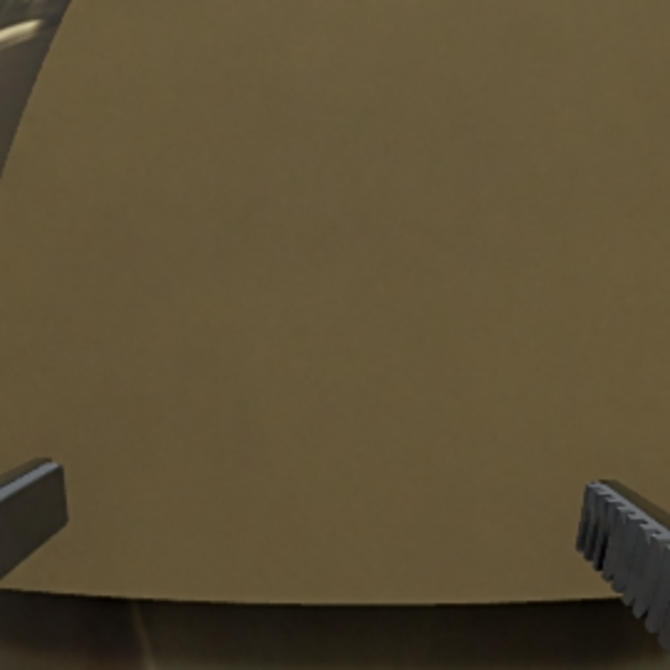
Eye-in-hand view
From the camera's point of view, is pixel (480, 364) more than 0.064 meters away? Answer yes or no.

yes

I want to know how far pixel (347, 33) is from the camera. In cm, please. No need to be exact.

approximately 18 centimeters

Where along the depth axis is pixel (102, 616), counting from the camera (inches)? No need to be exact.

approximately 6 inches

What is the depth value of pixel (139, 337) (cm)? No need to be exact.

approximately 16 centimeters

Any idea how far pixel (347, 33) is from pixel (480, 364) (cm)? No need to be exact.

approximately 12 centimeters

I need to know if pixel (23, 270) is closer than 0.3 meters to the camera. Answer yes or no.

yes

